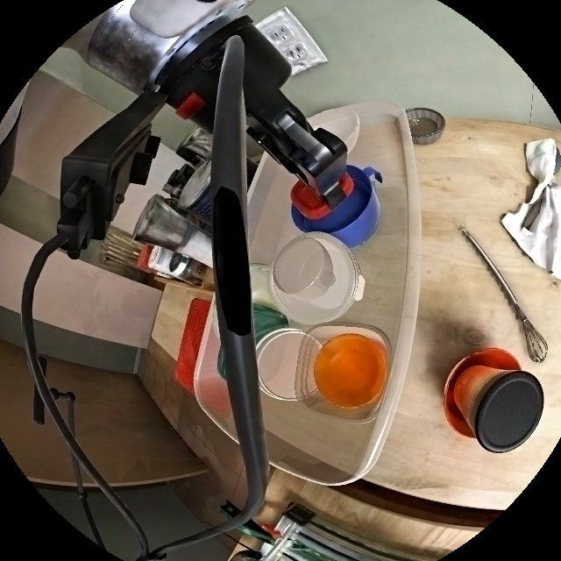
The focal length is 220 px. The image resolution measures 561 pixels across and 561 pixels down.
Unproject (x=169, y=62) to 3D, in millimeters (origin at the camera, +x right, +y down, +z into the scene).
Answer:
(-56, -111, 63)

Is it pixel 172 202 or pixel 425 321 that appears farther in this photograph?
pixel 172 202

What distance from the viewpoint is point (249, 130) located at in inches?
5.47

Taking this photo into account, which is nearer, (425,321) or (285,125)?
(285,125)

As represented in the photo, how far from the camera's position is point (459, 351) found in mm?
161

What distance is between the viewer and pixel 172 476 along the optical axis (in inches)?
42.03

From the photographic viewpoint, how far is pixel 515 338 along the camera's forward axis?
4.87 inches

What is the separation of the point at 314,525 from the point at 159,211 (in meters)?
0.469

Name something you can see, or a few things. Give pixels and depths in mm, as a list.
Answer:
- small orange bowl [340, 379]: 213 mm
- round tubs [312, 288]: 197 mm
- crumpled white sheet [529, 244]: 126 mm

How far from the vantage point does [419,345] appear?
0.190 m

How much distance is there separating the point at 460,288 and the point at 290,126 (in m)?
0.219

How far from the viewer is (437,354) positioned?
17.5cm

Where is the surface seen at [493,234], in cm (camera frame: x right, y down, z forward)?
(24.1, -5.2, 16.3)

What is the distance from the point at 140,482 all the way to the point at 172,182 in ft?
6.059

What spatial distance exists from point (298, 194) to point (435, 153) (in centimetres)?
22.2

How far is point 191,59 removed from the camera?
60 mm

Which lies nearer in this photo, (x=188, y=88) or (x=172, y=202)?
(x=188, y=88)

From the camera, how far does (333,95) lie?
282mm
